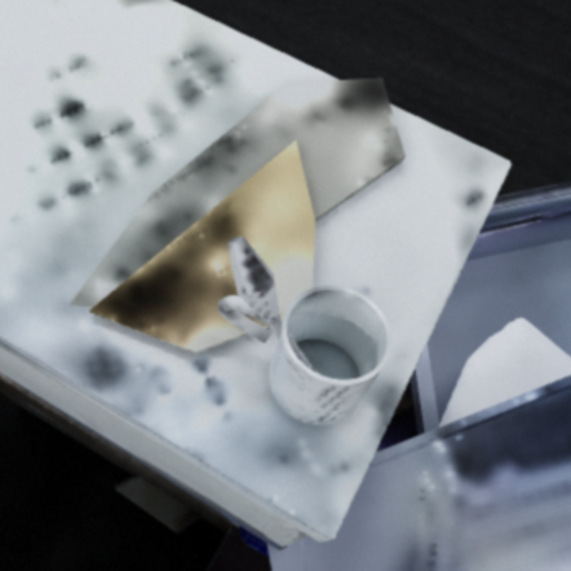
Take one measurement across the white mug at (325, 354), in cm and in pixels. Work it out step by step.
Physical size ≈ 6.4 cm
Opposite edges: (280, 332), (375, 379)
Size in the image = √((375 − 280)² + (379 − 332)²) = 106 px
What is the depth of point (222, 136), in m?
0.586
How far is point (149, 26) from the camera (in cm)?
64.5
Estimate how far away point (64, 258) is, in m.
0.541
